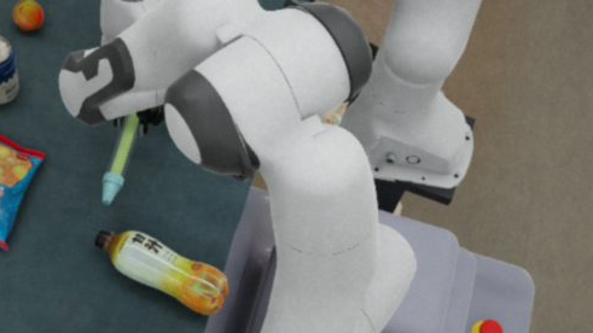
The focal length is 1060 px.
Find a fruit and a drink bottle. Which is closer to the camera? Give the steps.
Fruit: at (23, 12), depth ≈ 178.3 cm
Drink bottle: at (184, 275), depth ≈ 156.4 cm
Comparison: 156.4 < 178.3
Closer to the camera: drink bottle
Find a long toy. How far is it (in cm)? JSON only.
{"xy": [115, 168], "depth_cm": 163.0}
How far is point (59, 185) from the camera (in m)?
1.689
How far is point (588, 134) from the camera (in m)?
2.698
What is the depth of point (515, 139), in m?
2.671
